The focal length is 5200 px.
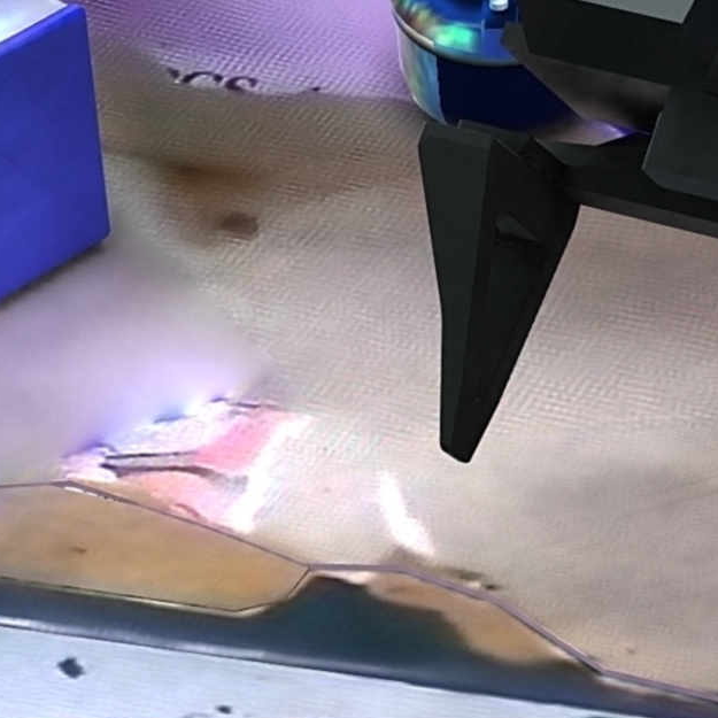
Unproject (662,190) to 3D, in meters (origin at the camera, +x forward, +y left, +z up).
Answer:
(1.276, -0.074, 0.041)

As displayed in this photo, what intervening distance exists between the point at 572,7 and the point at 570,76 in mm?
93

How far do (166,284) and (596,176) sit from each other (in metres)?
0.18

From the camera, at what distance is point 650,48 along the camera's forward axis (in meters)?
1.17

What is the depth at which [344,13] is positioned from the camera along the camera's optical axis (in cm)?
153.4

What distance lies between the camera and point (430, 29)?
1459 mm

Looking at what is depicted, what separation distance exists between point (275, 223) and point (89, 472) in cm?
12.2

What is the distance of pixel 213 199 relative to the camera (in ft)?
4.78

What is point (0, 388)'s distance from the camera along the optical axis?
1.39m

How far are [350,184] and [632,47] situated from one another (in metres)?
0.29

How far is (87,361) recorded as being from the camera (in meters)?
1.40

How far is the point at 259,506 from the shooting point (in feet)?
4.40

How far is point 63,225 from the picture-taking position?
1424 millimetres

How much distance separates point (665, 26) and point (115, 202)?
12.99 inches

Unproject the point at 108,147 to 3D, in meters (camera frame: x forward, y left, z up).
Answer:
(1.483, 0.071, 0.060)

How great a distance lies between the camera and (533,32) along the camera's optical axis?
118.5 centimetres

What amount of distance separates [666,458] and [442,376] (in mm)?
111

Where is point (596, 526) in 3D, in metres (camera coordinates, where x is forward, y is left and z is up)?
(1.324, -0.061, -0.043)
